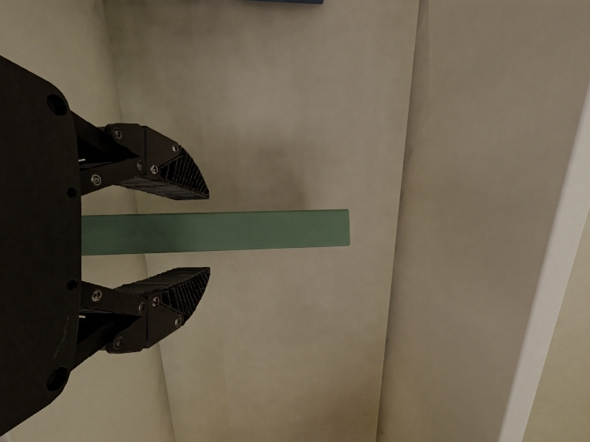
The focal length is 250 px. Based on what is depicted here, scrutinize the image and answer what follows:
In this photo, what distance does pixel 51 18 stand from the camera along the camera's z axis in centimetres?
20.4

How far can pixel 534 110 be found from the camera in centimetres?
17.2

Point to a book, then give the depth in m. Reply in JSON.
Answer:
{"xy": [323, 229], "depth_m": 0.174}

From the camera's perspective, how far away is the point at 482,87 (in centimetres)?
21.3

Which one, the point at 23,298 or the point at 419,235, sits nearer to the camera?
the point at 23,298

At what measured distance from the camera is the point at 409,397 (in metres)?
0.34

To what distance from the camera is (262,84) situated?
0.30 m

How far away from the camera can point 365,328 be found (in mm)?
405

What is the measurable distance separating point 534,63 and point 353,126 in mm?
177

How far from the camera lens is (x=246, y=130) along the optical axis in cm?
31.4

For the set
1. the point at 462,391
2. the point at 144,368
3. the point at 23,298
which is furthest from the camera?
the point at 144,368

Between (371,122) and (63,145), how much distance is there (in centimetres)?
32.2

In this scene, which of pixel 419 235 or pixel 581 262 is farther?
pixel 581 262

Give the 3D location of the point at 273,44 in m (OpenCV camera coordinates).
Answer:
(-0.024, -0.204, 0.293)

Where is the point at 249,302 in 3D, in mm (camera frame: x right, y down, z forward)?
(-67, 120, 374)

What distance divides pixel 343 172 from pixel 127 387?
0.37 meters

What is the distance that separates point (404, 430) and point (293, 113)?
462mm

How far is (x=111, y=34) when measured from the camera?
27.7cm
